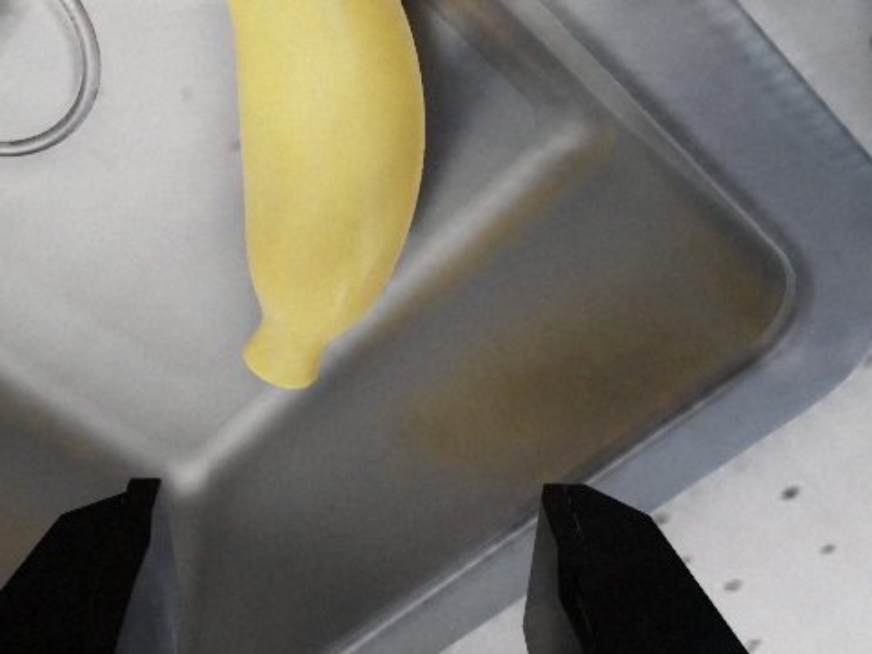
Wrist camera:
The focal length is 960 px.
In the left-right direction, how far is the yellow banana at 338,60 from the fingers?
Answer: 0.003 m left.
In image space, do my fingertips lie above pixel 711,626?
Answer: Yes.
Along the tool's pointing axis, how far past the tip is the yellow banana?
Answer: 0.065 m.
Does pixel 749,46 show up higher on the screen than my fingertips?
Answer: Yes.
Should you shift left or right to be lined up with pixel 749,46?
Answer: Right.
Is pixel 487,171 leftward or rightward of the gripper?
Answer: Right.
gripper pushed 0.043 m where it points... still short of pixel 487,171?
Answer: Yes.
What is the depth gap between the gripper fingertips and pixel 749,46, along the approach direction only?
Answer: 0.029 m.
